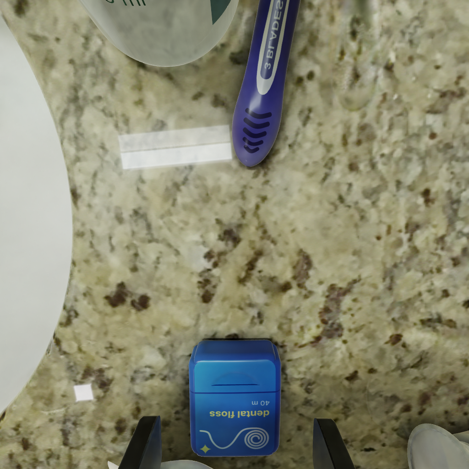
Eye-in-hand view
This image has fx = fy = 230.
fingertips to the dark blue razor: right 0.9 centimetres, up 12.9 centimetres, forward 1.0 centimetres
wrist cam up-down from the tool axis to pixel 96,124: up 12.0 centimetres
left or right from the fingertips to pixel 464,312: right
